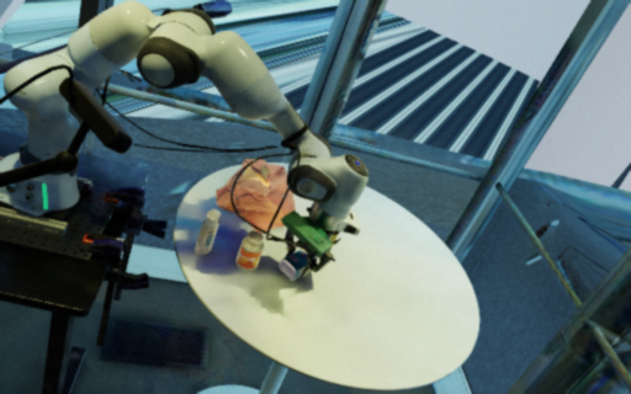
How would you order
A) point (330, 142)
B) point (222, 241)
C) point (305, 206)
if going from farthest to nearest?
point (330, 142), point (305, 206), point (222, 241)

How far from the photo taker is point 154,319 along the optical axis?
2.526 m

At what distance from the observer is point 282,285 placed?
4.642 feet

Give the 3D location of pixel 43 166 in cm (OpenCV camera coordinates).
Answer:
(-41.2, -4.6, 84.6)

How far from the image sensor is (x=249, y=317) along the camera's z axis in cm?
128.8

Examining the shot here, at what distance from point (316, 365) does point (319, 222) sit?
0.323 metres

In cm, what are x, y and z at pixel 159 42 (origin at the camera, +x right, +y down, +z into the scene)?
(-29.4, -29.2, 105.2)

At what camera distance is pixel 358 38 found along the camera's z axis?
2161 millimetres

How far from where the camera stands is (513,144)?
100.13 inches

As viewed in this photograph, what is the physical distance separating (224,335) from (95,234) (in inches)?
51.91

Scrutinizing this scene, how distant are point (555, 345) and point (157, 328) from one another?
1.654m

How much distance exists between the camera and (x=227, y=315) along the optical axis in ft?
4.159

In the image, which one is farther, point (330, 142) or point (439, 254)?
point (330, 142)

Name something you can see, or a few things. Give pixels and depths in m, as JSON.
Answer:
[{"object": "blue mint box", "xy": [300, 260], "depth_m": 1.435}, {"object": "pill bottle", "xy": [247, 259], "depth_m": 1.389}, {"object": "white shampoo bottle", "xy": [203, 248], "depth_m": 1.390}]

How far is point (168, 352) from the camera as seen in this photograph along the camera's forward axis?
240.6 cm

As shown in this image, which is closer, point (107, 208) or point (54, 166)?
point (54, 166)

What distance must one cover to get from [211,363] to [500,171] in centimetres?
158.2

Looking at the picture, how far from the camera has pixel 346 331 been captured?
1.358m
